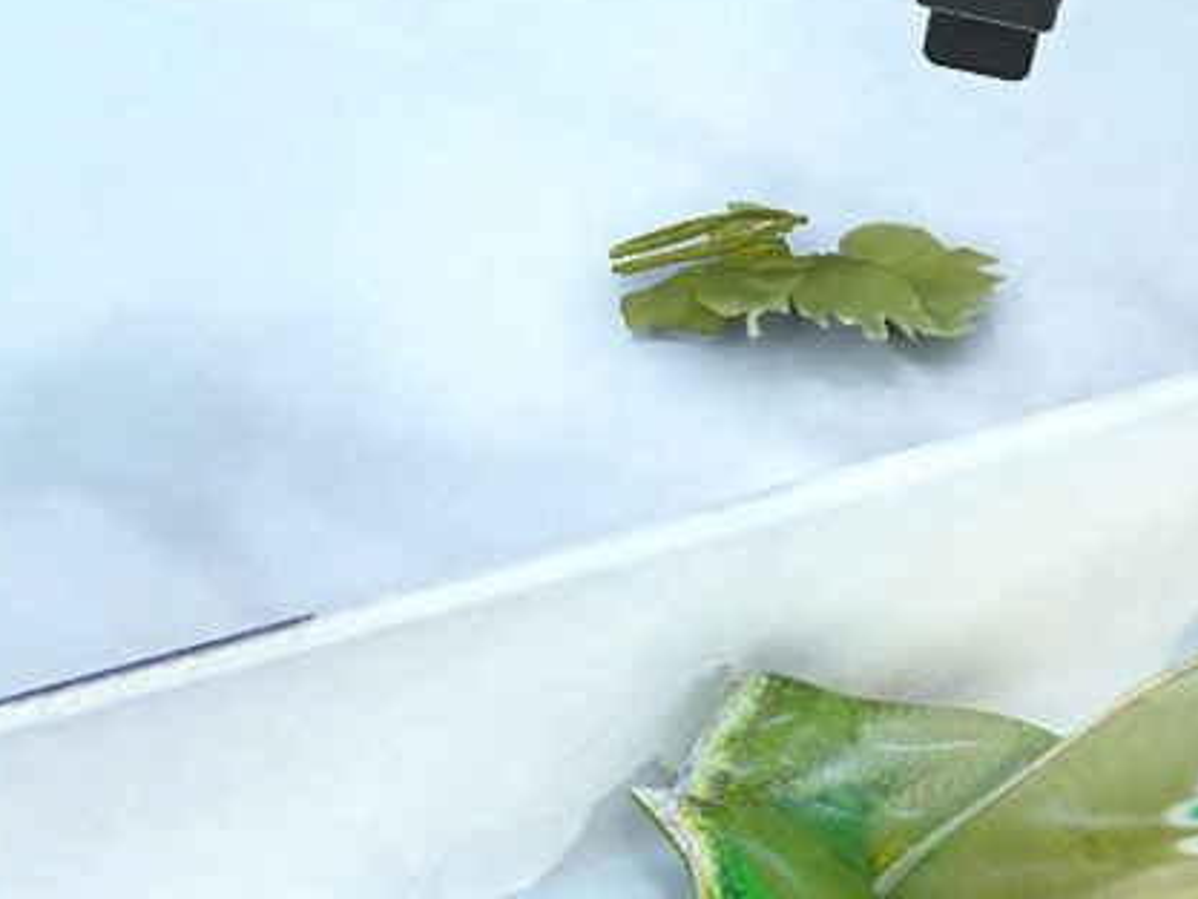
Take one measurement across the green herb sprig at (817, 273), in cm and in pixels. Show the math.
Real span ≈ 8.2 cm
Endpoints: (620, 262), (996, 283)
Span in the image = √((996 − 620)² + (283 − 262)²) = 377 px
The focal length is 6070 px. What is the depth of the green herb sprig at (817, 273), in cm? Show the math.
Distance = focal length × real span ÷ span in the image = 6070 × 8.2 ÷ 377 = 132.0 cm
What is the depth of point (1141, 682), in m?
1.26
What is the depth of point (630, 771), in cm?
122.9
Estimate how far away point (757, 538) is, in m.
1.21
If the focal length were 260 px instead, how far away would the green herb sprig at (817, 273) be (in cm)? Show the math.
Distance = focal length × real span ÷ span in the image = 260 × 8.2 ÷ 377 = 5.7 cm
